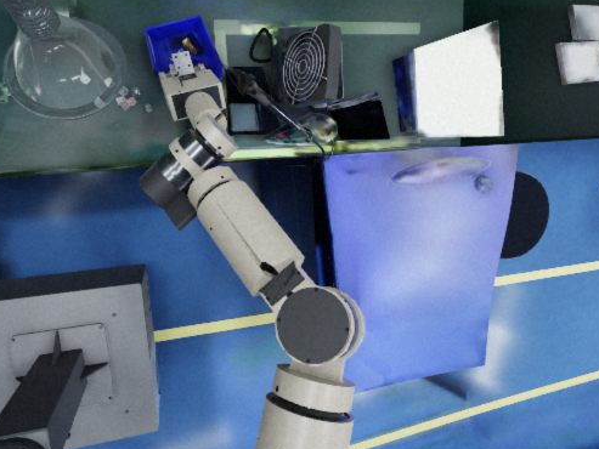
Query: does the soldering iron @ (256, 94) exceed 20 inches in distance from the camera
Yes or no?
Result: yes
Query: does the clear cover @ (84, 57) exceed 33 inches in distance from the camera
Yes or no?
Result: no
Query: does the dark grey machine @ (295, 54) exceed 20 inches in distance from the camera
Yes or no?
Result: yes
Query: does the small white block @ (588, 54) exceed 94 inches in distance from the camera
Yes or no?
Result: no
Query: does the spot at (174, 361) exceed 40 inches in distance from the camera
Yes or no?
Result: yes
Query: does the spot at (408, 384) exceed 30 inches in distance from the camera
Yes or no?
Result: yes
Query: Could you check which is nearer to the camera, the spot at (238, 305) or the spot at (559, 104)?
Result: the spot at (559, 104)
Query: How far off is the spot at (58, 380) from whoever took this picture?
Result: 39.4 inches
